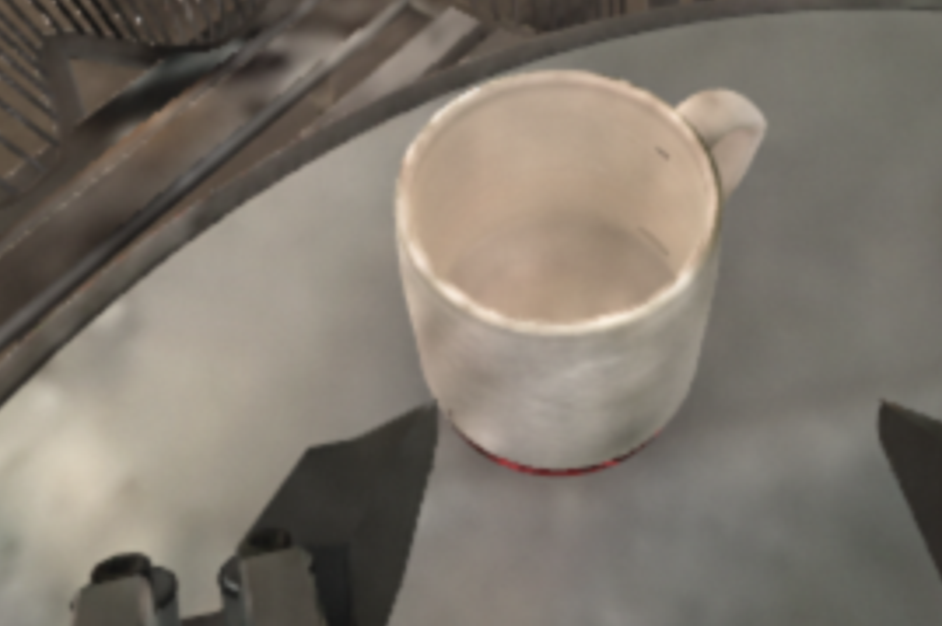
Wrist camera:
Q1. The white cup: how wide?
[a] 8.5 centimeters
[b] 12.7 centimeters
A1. [a] 8.5 centimeters

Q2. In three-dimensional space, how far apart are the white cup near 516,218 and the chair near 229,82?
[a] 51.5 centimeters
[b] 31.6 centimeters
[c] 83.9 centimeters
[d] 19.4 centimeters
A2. [a] 51.5 centimeters

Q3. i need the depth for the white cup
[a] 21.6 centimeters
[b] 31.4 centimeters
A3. [b] 31.4 centimeters

